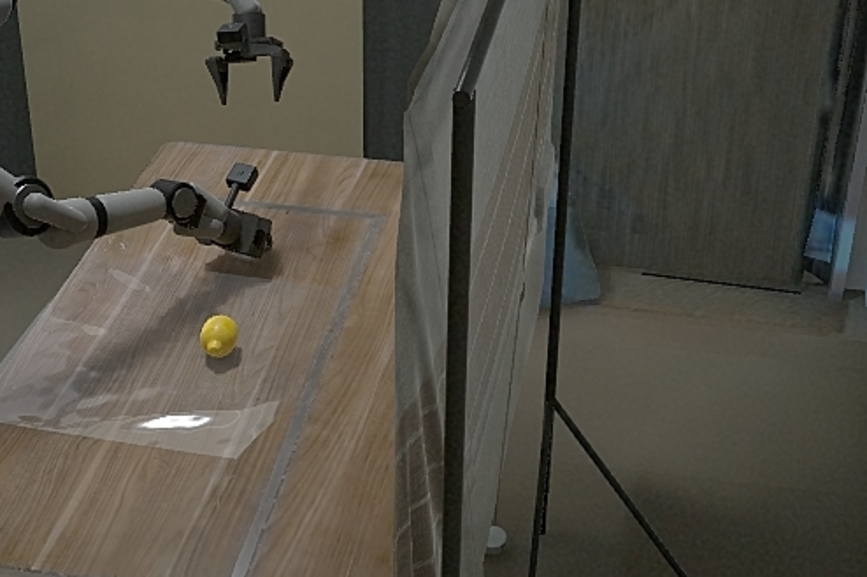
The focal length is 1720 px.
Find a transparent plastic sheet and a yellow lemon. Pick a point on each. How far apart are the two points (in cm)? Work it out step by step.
Transparent plastic sheet: pixel (90, 335), depth ~ 270.5 cm
Yellow lemon: pixel (214, 337), depth ~ 260.7 cm
Offset in the image plane ~ 20.1 cm
Depth offset = 270.5 - 260.7 = 9.8 cm
Distance = sqrt(offset in the image plane**2 + depth offset**2) = sqrt(20.1**2 + 9.8**2) = 22.4 cm
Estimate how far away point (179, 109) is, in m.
4.539
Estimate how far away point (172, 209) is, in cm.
265.9
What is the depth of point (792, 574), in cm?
350.4
